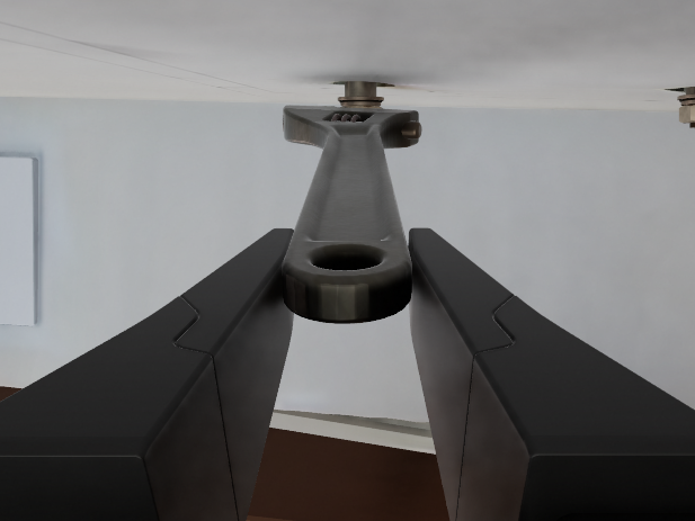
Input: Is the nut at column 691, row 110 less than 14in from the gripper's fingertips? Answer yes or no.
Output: yes
